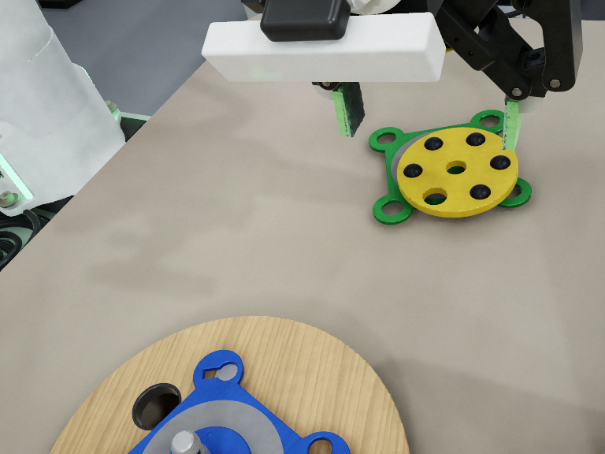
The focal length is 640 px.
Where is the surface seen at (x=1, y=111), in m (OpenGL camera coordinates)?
(-0.296, 0.113, -0.630)

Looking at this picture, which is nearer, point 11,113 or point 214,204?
point 214,204

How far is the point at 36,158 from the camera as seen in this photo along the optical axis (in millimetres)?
664

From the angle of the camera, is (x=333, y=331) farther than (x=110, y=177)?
No

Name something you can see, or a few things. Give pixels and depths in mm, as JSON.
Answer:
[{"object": "yellow disc", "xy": [476, 154], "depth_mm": 409}]

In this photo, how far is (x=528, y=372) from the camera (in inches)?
12.37

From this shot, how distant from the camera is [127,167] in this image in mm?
521

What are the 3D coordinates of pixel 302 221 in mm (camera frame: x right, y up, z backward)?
(0, 4, -428)

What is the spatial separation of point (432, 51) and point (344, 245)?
217 mm

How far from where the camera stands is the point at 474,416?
30.5cm

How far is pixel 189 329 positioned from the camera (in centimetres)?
34.7

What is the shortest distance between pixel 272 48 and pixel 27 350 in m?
0.286

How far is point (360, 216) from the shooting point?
41.8 cm

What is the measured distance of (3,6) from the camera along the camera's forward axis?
1.904ft

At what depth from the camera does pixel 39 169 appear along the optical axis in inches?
26.42

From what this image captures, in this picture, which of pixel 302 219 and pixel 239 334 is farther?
pixel 302 219

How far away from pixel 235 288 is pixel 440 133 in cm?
17.1

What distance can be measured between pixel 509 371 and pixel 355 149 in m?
0.208
